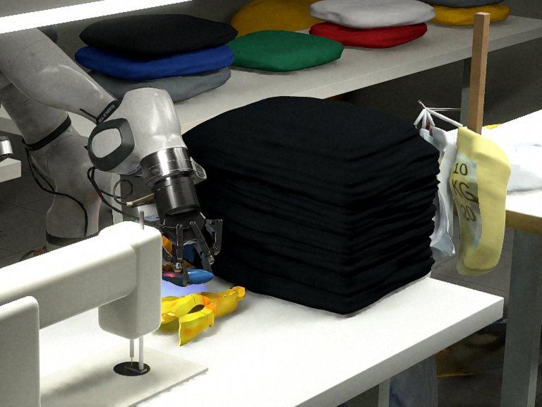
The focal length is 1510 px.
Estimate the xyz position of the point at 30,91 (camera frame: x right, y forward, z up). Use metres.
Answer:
(-0.445, 2.790, 0.207)

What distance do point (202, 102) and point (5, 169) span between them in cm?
84.6

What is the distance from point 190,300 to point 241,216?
27.9 centimetres

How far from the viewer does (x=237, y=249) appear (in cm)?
284.7

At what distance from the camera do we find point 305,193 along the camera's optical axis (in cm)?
271.3

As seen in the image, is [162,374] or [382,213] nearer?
[162,374]

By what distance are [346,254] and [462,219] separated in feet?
2.074

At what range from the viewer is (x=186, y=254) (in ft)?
9.599

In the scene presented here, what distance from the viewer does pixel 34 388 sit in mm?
2181

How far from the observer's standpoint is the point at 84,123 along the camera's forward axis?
13.185 feet

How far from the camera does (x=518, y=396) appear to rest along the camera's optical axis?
3.553 meters

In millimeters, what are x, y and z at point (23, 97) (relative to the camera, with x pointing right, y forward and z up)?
(-500, 3042, 214)

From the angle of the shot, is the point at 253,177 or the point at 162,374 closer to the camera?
the point at 162,374

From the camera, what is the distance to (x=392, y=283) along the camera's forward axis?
9.253ft

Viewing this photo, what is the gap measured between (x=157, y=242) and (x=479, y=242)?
3.457ft

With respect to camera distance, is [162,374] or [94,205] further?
[94,205]

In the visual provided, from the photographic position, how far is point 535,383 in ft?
11.668
